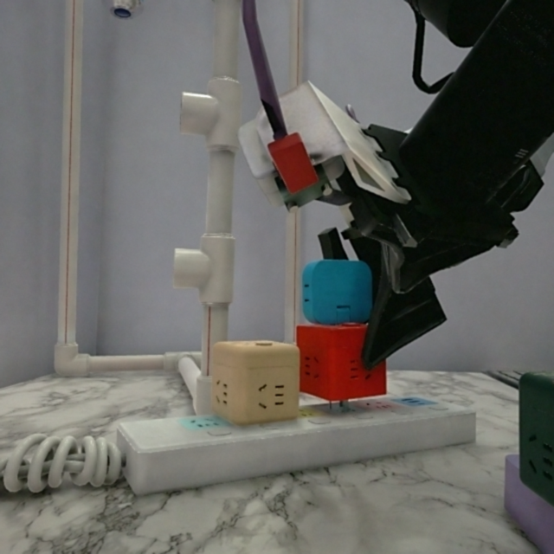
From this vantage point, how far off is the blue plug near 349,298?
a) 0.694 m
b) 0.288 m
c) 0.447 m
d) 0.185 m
c)

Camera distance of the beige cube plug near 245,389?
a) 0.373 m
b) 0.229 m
a)

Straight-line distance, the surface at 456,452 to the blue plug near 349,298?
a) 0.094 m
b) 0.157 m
b)

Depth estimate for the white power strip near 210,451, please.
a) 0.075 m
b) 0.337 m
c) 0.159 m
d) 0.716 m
b)

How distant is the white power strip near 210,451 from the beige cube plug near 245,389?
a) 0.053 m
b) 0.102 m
a)

